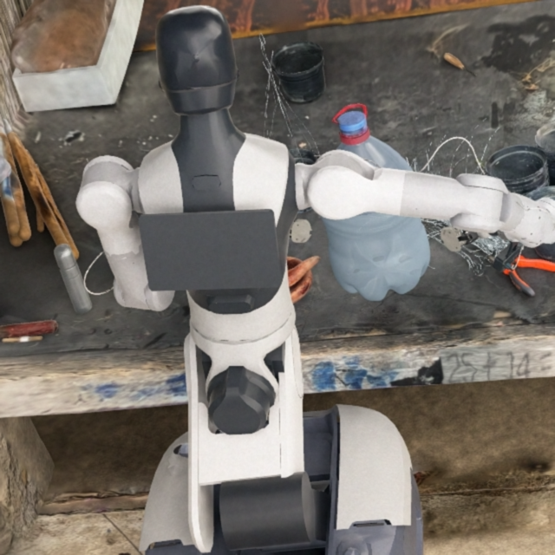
Seen from the camera, the white box at (51, 92) lies at a depth of 5.48 meters.
Seen from the camera, the spot at pixel (197, 44) lies at a depth of 3.66 meters.
Seen from the camera, the black pot at (316, 82) lies at a depth of 5.27 meters.
Seen from the camera, the spot at pixel (223, 377) lies at a depth of 4.07 meters.
Seen from the camera, the spot at pixel (254, 219) lies at a depth of 3.75 meters.
